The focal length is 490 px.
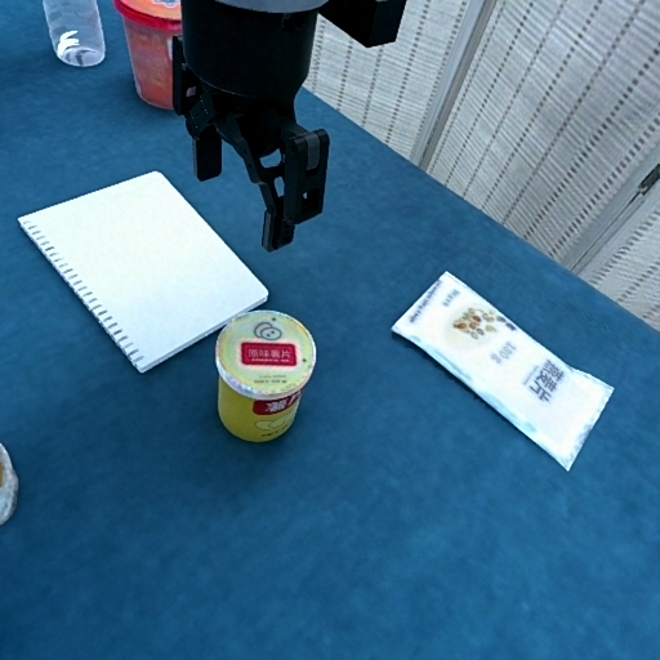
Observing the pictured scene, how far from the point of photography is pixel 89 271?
1.494 ft

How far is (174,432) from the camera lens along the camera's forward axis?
0.392 m

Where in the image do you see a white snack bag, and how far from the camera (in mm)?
[500, 352], 489 mm

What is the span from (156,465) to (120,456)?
0.028 meters

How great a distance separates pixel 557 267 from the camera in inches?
23.72

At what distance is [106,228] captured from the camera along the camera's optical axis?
489 mm

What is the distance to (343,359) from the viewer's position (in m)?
0.464

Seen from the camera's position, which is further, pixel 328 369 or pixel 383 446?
pixel 328 369

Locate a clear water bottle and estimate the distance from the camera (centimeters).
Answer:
[68, 44], 62.4 centimeters

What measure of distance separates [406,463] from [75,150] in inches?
19.51

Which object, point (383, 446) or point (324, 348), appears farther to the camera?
point (324, 348)

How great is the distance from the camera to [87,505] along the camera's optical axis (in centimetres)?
34.9

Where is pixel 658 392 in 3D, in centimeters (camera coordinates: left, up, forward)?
(-34.4, -6.6, 51.6)

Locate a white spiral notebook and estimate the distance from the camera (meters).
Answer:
(152,298), 0.451 meters

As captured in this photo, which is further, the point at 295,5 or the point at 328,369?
the point at 328,369

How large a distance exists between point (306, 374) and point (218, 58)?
7.80 inches

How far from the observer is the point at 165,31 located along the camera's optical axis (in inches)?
21.80

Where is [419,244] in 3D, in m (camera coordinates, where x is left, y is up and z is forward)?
(-0.105, 0.101, 0.578)

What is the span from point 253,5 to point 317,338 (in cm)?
28.9

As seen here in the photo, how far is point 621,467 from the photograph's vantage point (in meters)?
0.454
